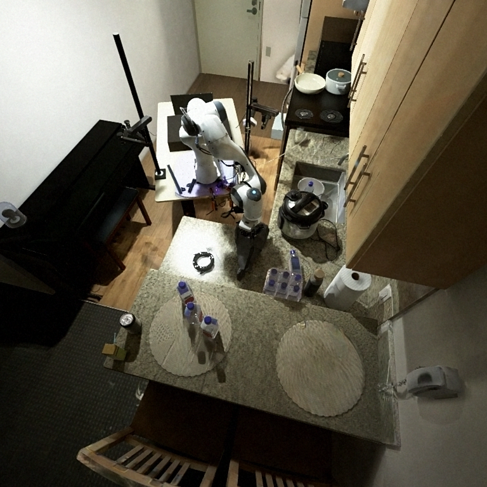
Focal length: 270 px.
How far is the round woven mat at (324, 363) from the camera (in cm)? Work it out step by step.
Actual span ≈ 38.5 cm
Edges: (290, 398), (350, 338)
Span in pixels = √((350 - 290)² + (398 - 338)²) = 85 px
Depth = focal length · actual span / span in pixels = 270 · 38.5 / 85 = 122.3 cm
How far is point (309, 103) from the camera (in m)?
2.429
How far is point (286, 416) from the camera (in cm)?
108.4
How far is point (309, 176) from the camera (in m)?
2.189
